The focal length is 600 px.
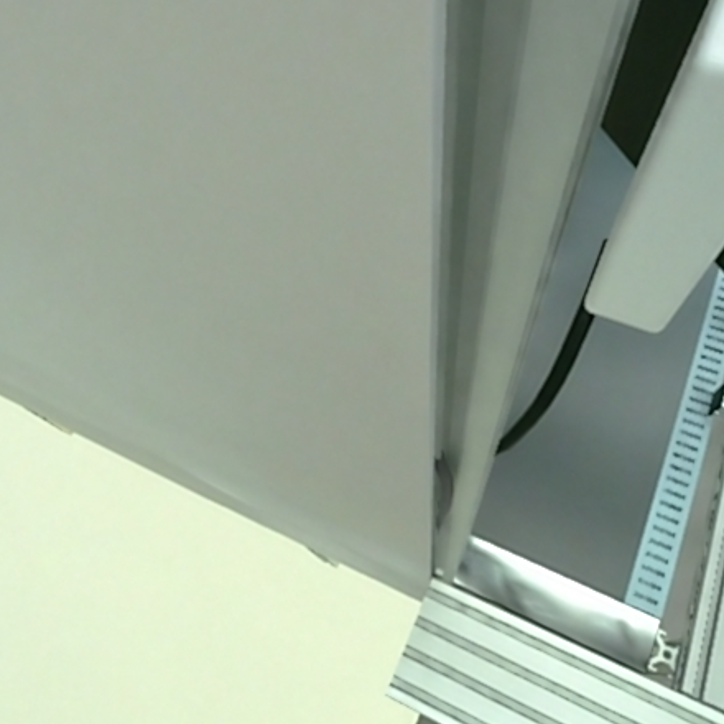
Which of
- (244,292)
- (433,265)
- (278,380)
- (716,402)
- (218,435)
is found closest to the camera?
(433,265)

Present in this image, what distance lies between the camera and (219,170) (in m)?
0.109

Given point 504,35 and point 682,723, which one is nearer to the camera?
point 504,35

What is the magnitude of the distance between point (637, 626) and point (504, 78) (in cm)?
63.6

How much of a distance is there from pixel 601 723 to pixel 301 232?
61.5cm

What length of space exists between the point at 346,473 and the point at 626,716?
456 millimetres

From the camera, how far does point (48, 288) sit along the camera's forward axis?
240 millimetres

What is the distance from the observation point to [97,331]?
0.875 ft

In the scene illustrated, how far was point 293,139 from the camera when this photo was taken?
0.092 meters

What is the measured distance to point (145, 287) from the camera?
184 mm

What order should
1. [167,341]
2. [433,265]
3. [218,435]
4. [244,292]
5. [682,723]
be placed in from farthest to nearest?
[682,723] > [218,435] > [167,341] > [244,292] > [433,265]

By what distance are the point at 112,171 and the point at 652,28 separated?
16.7 centimetres

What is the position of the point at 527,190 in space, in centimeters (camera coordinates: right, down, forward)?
(2.6, -2.7, 9.6)

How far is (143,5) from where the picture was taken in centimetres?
8.2

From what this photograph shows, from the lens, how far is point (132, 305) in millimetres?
208

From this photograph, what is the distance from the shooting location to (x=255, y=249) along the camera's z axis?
0.425 feet

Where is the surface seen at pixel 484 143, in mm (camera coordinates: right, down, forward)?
(21, -37, 104)

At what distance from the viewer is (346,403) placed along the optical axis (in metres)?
0.197

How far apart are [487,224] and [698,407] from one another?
664 millimetres

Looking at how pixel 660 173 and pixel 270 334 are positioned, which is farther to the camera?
pixel 270 334

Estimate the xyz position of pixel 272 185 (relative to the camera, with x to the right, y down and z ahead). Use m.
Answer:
(-0.016, -0.031, 0.105)

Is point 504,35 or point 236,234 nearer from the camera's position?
point 504,35

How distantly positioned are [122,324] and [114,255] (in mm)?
70
